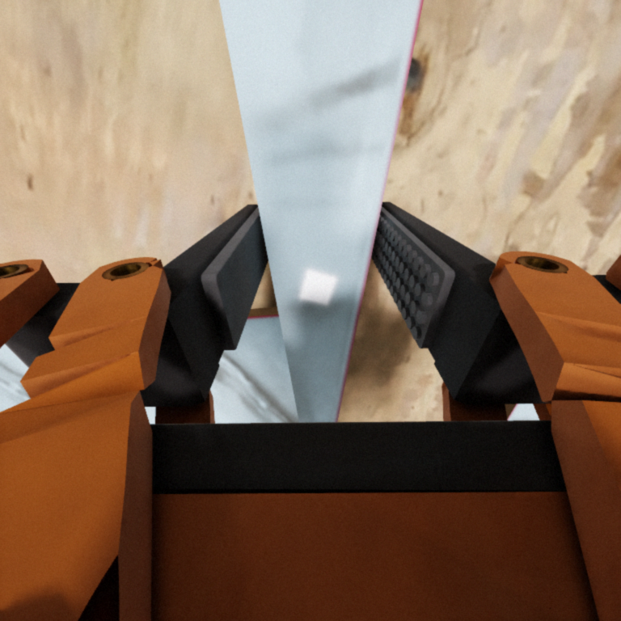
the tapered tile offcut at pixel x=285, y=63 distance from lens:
2.9 in
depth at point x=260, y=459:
0.8 in
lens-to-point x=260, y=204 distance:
3.3 in
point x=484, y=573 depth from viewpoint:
0.5 in
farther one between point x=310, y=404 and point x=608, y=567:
point x=310, y=404
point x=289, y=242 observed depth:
3.5 in
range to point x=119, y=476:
0.5 in
